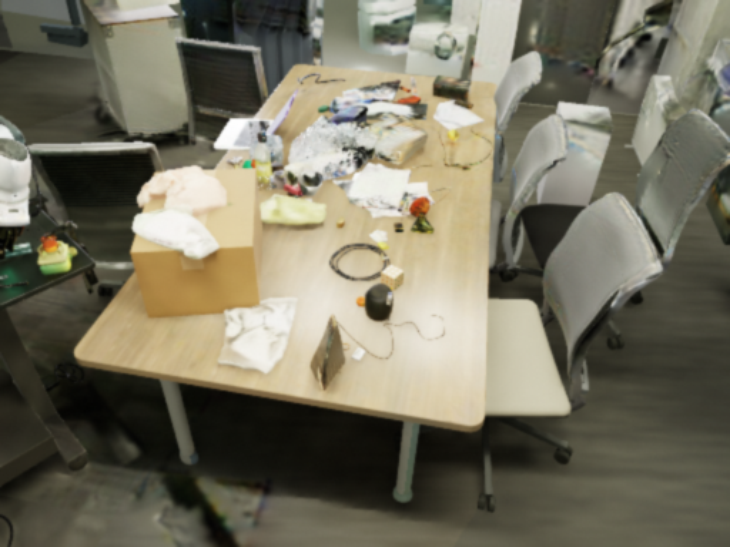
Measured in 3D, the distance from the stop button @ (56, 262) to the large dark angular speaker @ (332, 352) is 0.84 meters.
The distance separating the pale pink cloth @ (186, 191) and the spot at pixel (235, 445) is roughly 1.06 meters.
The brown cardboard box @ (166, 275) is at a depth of 1.77 meters.
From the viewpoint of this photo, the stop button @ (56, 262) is 1.70 meters away.
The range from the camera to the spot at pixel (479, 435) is 2.42 meters.
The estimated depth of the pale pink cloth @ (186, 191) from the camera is 1.86 meters.
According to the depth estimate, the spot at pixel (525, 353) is 2.12 meters from the camera.
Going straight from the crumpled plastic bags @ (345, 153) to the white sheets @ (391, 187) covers 0.26 meters.
